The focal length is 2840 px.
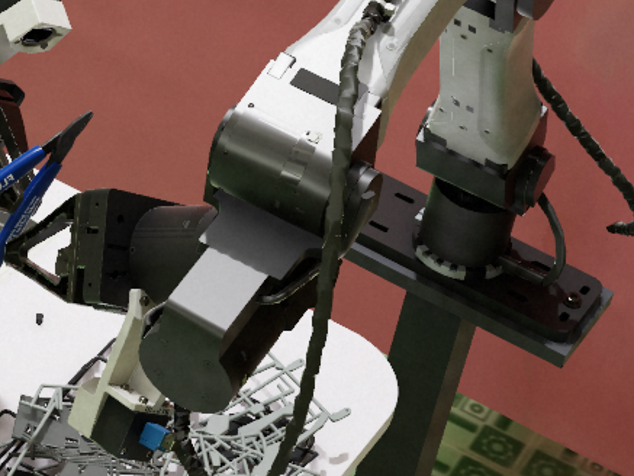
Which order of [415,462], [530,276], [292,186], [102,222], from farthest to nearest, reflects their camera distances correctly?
[415,462] → [530,276] → [102,222] → [292,186]

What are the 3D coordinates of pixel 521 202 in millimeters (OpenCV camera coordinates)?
(137, -24, 1907)

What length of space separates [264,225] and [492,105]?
1.075ft

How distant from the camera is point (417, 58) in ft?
5.057

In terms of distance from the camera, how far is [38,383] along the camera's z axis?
6.000ft

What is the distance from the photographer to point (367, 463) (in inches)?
83.07

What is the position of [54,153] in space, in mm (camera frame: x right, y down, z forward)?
(-154, -50, 1657)

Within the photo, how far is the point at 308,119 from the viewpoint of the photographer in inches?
57.89

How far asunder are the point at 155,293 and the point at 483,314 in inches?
17.14

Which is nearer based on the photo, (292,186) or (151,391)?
(292,186)

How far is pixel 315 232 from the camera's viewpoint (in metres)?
1.474

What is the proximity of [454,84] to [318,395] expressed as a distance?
23.3cm

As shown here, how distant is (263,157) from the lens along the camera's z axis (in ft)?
4.800

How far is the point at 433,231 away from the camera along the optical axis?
1.955 meters

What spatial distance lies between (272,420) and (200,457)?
51mm

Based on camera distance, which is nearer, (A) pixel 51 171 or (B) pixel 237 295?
(B) pixel 237 295

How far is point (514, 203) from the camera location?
6.297ft

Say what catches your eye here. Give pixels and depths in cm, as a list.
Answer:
- blue nippers (73, 131): 165.5 cm
